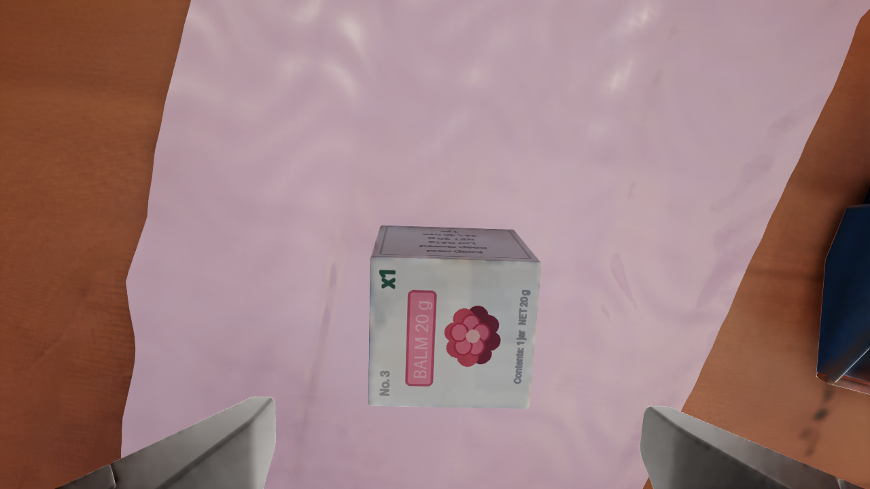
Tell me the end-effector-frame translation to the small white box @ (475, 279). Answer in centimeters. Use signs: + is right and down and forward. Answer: (+0.7, -1.9, +4.3)
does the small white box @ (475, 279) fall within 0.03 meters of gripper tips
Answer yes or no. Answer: no
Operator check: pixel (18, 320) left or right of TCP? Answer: left
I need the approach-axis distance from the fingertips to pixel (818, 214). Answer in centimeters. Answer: 8.9
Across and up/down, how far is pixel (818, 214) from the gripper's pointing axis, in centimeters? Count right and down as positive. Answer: (+13.0, -2.9)
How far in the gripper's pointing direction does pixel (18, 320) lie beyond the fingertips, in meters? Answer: 0.088
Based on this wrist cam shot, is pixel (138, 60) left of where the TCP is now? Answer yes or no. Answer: yes
